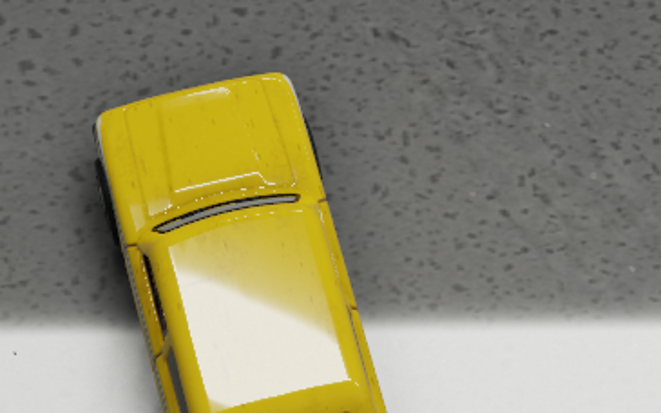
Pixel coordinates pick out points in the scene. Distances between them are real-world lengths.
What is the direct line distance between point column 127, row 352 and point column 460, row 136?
8.3 cm
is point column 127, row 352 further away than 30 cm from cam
Yep
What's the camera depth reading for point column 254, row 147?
54.7 cm
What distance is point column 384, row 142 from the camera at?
57.7 cm
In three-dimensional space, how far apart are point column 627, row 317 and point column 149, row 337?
10.0 cm
